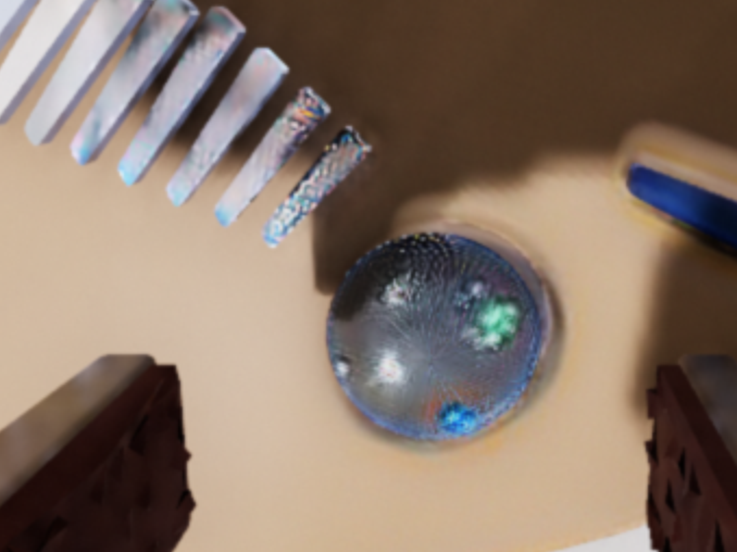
measured depth of the dark glass bead seen at (418, 314) = 4.7 inches
distant one of the point at (33, 418), the thin iridescent strip seen at (314, 185) = the thin iridescent strip seen at (314, 185)
the point at (288, 79) camera distance = 5.0 inches
distance camera to the point at (527, 198) = 5.0 inches
dist the thin iridescent strip seen at (314, 185) to the dark glass bead seen at (418, 314) = 0.8 inches
the point at (553, 227) to the point at (431, 309) straight line = 0.8 inches
